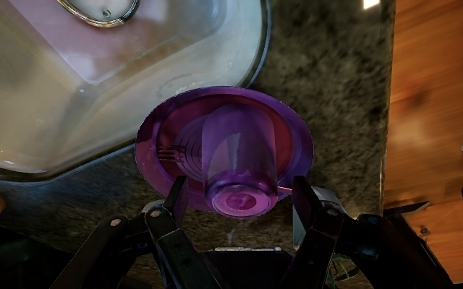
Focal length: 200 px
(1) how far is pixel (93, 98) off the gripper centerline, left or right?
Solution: That's 27.9 centimeters left.
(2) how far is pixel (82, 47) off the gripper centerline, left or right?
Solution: That's 27.6 centimeters left.
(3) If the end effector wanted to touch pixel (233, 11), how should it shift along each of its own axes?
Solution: The gripper should go 0.5 centimeters left, 14.2 centimeters up and 12.3 centimeters forward.
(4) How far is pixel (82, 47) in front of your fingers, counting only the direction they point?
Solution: Approximately 26.2 centimeters.
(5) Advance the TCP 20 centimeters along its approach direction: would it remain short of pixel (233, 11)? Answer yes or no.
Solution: no
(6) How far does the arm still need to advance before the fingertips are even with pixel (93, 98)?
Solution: Around 26.1 centimeters to go.
